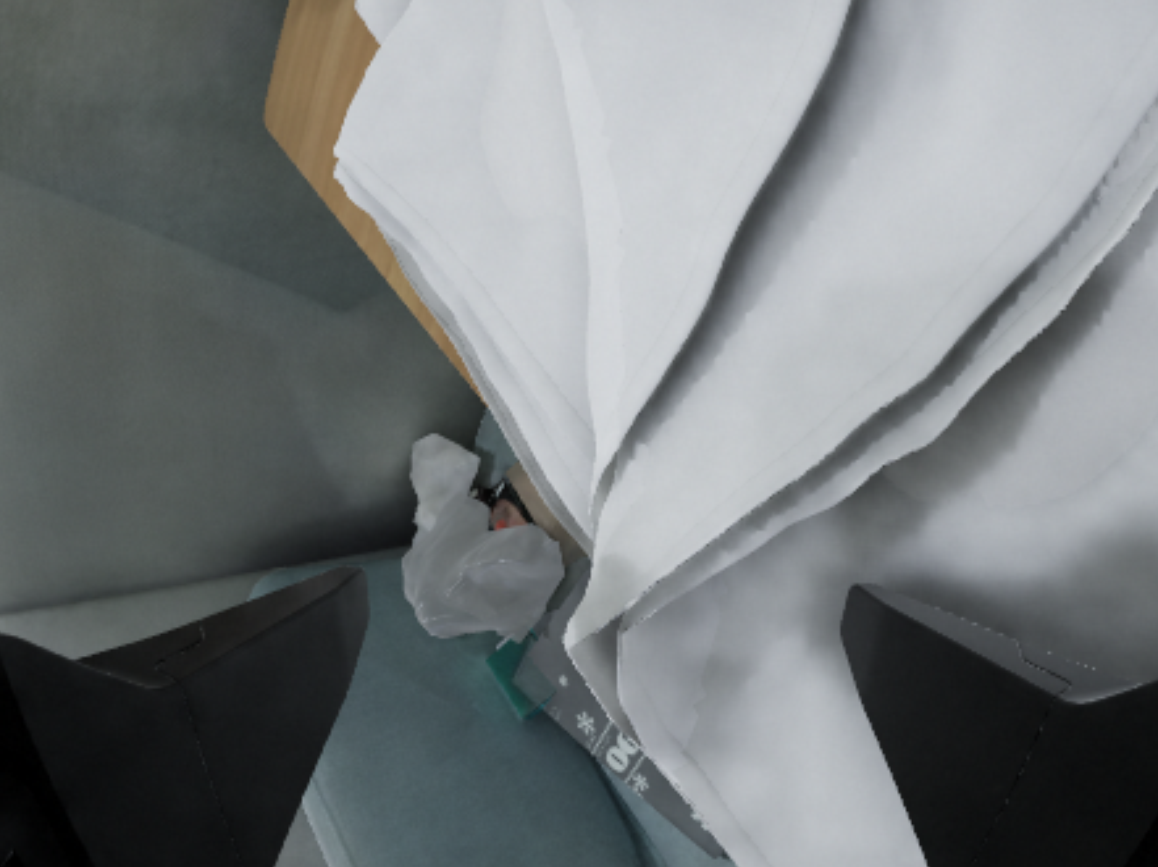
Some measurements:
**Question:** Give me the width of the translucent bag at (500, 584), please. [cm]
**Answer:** 13.8

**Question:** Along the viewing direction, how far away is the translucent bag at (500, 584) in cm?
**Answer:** 58.7

